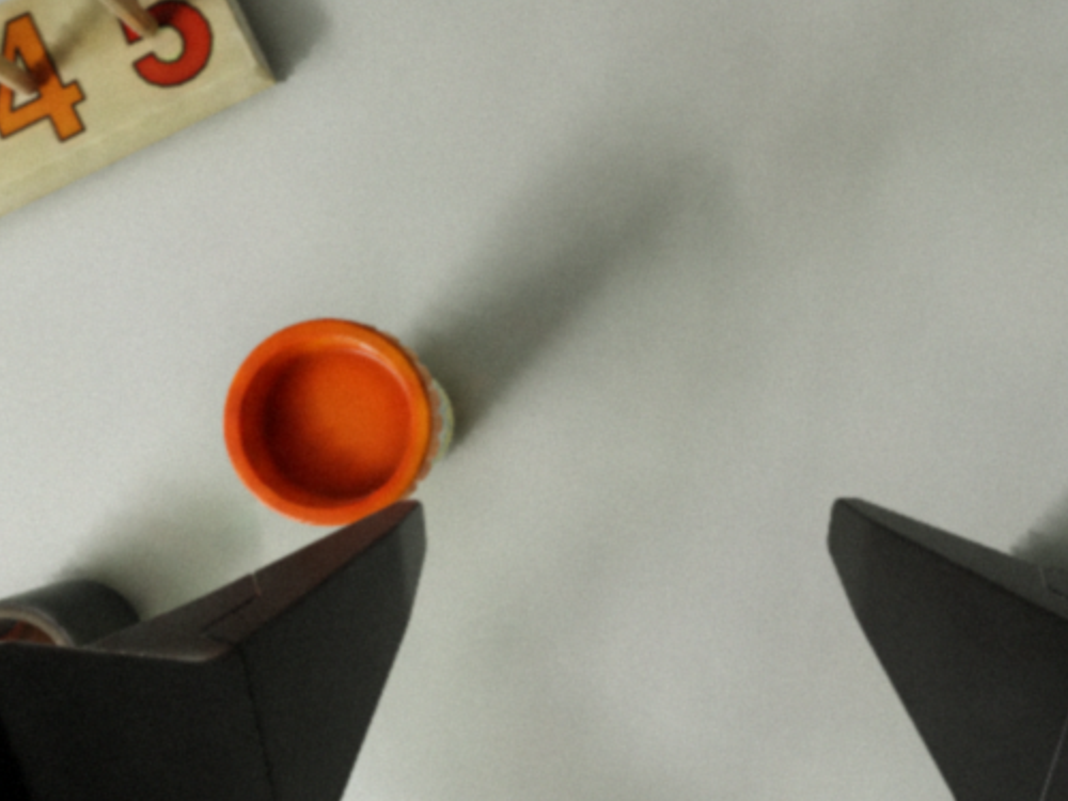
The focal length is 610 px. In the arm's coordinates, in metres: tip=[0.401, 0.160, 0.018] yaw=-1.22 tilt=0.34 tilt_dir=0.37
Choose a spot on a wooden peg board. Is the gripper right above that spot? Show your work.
Wooden peg board: at (5, 127)
Where the gripper would land: (607, 481)
Gap right in the image ≈ -0.184 m
Gap up in the image ≈ 0.111 m
Image right, in the arm's axes = (cos(yaw), sin(yaw)) = (cos(-1.22), sin(-1.22)) = (0.344, -0.939)
Image up, in the arm's axes = (-sin(yaw), cos(yaw)) = (0.939, 0.344)
Move = gap right × image right + gap up × image up = -0.184 × (0.344, -0.939) + 0.111 × (0.939, 0.344) = (0.041, 0.211) m
Target = tip + move = (0.401, 0.160) + (0.041, 0.211) = (0.442, 0.371) m
Distance to move = √(0.041² + 0.211²) = 0.215 m
Lined up (within 0.02 m)? 0.215 ≥ 0.02, so no
